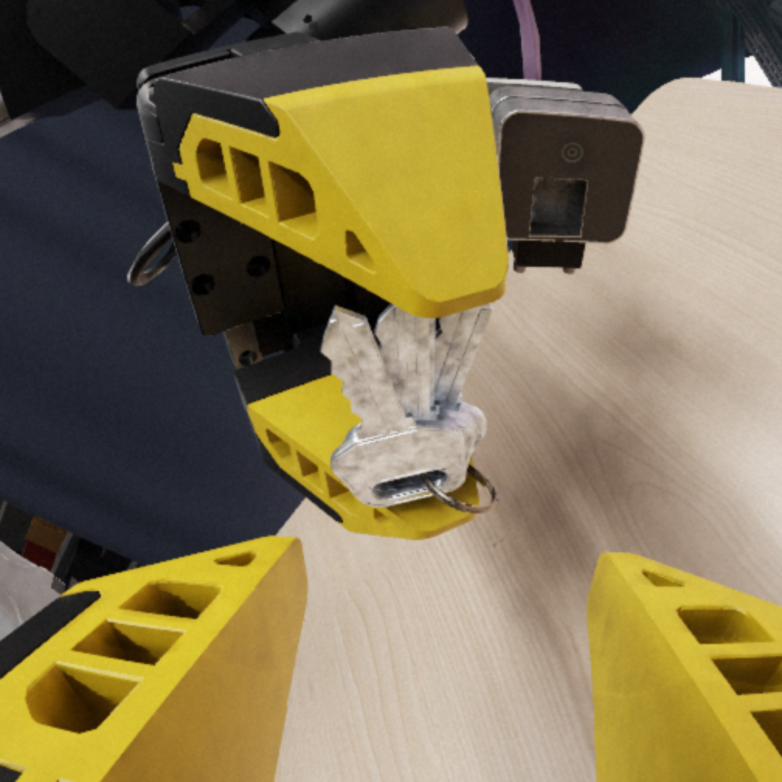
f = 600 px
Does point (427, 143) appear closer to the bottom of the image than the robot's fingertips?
no
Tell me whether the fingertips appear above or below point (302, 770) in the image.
above
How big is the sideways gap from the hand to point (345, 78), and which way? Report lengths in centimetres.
left 1.9 cm
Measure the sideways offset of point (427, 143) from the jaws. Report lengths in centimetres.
left 0.6 cm
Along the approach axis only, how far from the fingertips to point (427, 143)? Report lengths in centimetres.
1.9 cm
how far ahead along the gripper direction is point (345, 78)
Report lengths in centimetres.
2.6 cm
